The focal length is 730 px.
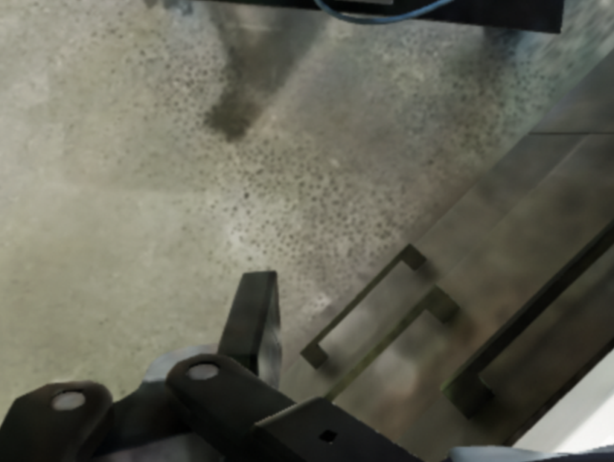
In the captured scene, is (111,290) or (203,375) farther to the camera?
(111,290)

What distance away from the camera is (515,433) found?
44.5 centimetres

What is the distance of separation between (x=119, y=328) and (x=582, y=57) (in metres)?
0.91

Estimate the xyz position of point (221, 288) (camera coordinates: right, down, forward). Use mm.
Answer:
(-144, 98, 1277)

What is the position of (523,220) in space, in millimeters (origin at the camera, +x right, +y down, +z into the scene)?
(237, -12, 790)

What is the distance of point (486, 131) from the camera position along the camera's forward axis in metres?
1.22

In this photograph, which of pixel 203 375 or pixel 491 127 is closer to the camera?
pixel 203 375

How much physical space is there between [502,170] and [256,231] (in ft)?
1.40

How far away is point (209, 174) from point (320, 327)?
0.32 metres

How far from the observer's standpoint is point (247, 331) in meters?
0.13

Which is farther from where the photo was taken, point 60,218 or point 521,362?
point 60,218

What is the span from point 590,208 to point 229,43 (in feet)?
2.46

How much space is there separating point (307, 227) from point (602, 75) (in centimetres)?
53.3

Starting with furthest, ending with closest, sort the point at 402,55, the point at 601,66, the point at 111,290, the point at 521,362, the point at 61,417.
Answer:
the point at 111,290, the point at 402,55, the point at 601,66, the point at 521,362, the point at 61,417

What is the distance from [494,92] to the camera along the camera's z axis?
3.964ft

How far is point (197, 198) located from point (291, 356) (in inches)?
12.37

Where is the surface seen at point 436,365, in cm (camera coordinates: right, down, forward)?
(11.7, 12.1, 65.9)

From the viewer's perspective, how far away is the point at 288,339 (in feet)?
4.21

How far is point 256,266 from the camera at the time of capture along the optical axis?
126.9 cm

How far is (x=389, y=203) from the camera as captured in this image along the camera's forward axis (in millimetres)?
1242

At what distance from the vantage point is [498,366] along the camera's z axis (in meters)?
0.54

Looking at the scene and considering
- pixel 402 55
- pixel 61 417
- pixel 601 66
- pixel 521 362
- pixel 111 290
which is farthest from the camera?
pixel 111 290

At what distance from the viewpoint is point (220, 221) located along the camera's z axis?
1.26 meters
